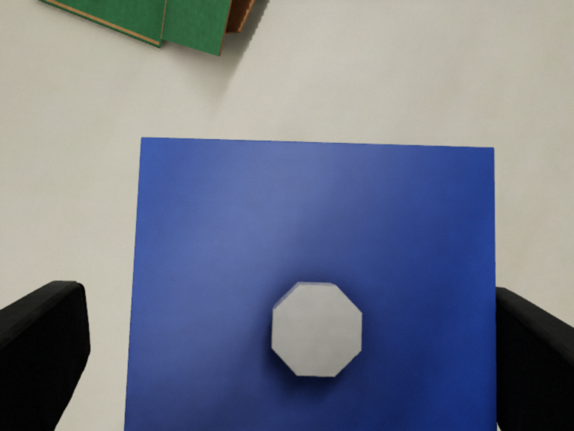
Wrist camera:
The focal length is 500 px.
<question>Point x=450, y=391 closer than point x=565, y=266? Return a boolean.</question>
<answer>true</answer>
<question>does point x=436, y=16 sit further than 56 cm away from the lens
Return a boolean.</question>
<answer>false</answer>
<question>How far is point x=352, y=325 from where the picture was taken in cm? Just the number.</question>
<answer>10</answer>
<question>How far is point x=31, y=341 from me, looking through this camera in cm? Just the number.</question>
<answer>10</answer>
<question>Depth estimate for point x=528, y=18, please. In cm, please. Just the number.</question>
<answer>32</answer>
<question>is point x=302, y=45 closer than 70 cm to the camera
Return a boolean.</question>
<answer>true</answer>
